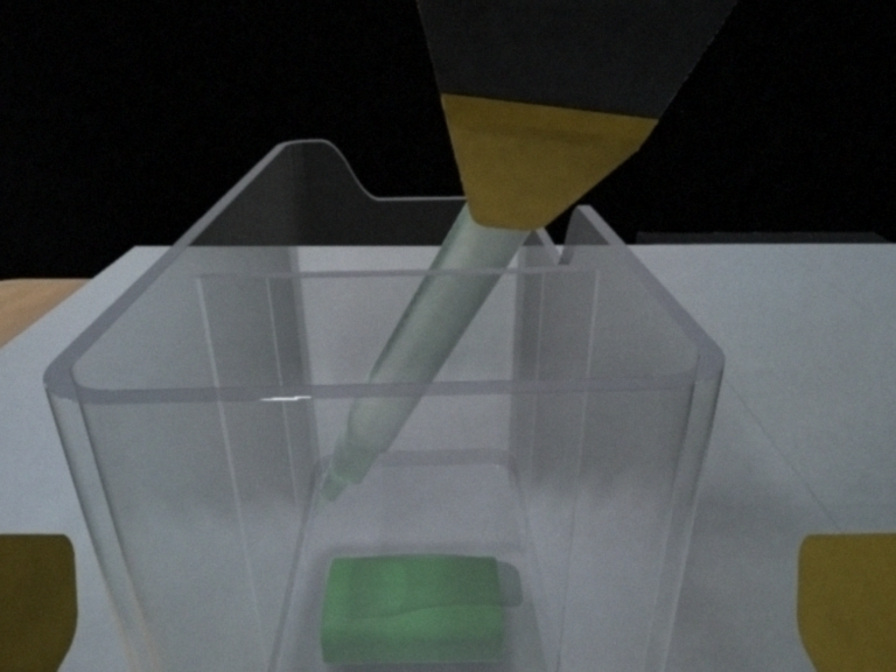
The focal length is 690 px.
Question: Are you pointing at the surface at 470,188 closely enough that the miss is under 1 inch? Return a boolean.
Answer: false

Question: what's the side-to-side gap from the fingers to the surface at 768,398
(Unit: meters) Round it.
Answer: right by 0.12

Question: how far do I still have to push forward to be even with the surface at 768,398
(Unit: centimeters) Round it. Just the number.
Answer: 16

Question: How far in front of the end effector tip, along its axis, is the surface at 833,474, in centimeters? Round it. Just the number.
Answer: 12

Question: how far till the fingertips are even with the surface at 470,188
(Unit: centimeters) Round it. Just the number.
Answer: 4

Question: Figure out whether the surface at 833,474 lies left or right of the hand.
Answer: right

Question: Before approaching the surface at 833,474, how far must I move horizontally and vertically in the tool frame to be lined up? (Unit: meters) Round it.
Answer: right by 0.12, down by 0.02

